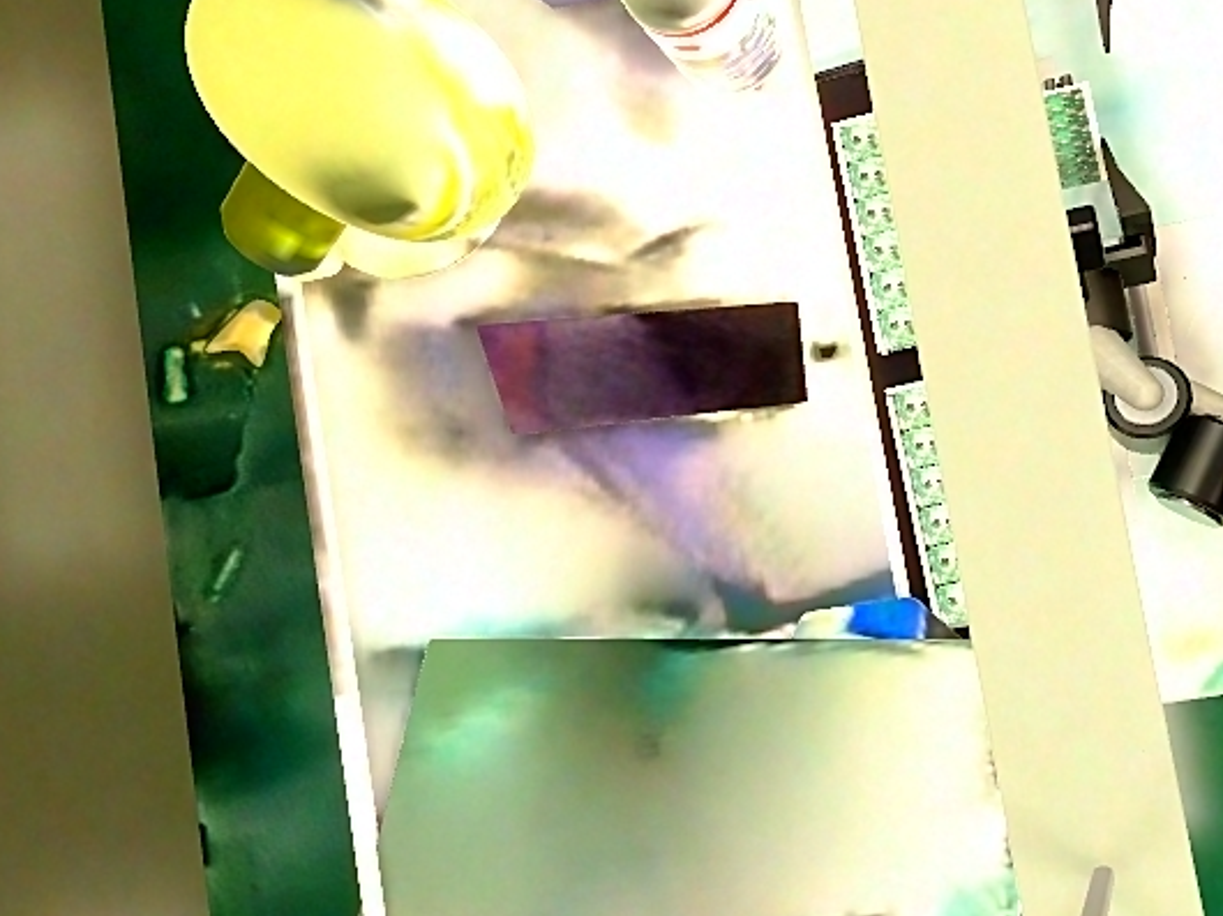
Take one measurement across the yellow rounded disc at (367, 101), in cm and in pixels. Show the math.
Physical span ≈ 17.9 cm
Edges: (224, 133), (514, 70)
Apparent span = √((514 - 224)² + (133 - 70)²) = 297 px
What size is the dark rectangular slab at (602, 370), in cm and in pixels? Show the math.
Physical span ≈ 19.9 cm
Edges: (493, 379), (805, 356)
Apparent span = √((805 - 493)² + (379 - 356)²) = 313 px
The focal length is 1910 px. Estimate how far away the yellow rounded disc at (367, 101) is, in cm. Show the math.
Depth = focal length × physical span / apparent span = 1910 × 17.9 / 297 = 115.1 cm
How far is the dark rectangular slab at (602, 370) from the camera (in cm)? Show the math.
Depth = focal length × physical span / apparent span = 1910 × 19.9 / 313 = 121.4 cm
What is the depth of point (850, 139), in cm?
149.7
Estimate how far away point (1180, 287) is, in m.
1.49
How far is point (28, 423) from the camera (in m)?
2.73
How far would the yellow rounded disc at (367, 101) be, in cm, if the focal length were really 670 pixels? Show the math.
Depth = focal length × physical span / apparent span = 670 × 17.9 / 297 = 40.4 cm
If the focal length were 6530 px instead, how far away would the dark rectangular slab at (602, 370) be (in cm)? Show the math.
Depth = focal length × physical span / apparent span = 6530 × 19.9 / 313 = 415.2 cm
